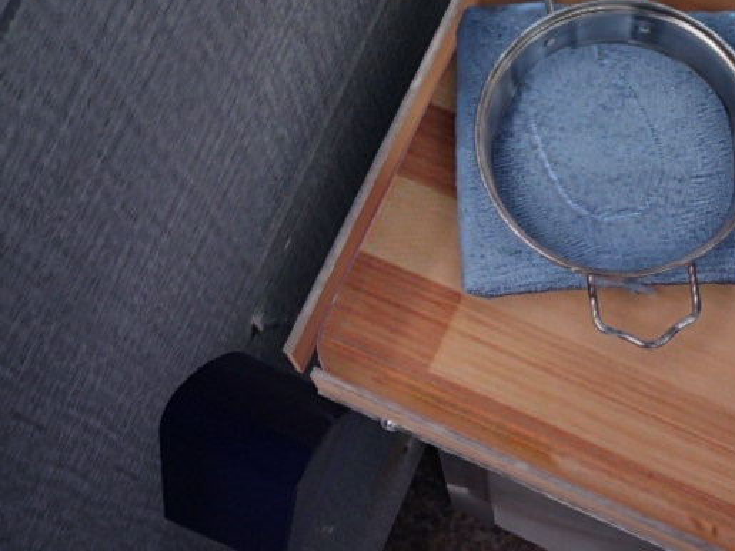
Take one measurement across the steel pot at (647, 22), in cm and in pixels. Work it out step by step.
Physical size ~ 9.9 cm
Edges: (555, 263), (692, 17)
Size in pixels = sqrt((692 - 555)**2 + (263 - 17)**2) = 282 px
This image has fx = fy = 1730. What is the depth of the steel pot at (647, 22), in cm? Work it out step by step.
Depth = focal length * physical size / size in pixels = 1730 * 9.9 / 282 = 60.7 cm
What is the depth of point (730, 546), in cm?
58.2
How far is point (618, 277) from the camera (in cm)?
58.7
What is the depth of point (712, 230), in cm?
59.7
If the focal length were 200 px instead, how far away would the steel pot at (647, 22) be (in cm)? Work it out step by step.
Depth = focal length * physical size / size in pixels = 200 * 9.9 / 282 = 7.0 cm
